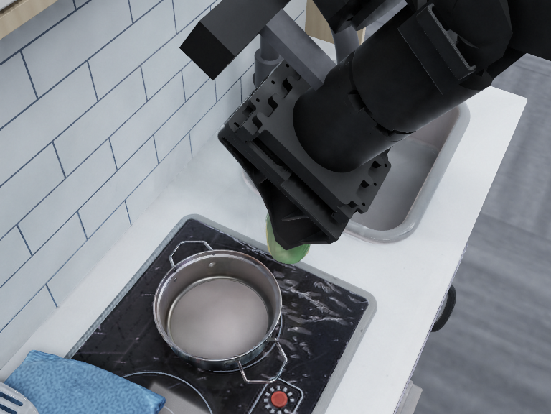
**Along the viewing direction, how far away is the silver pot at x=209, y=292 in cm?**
50.7 cm

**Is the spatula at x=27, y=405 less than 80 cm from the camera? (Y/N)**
Y

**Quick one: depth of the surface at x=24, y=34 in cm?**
35.8 cm

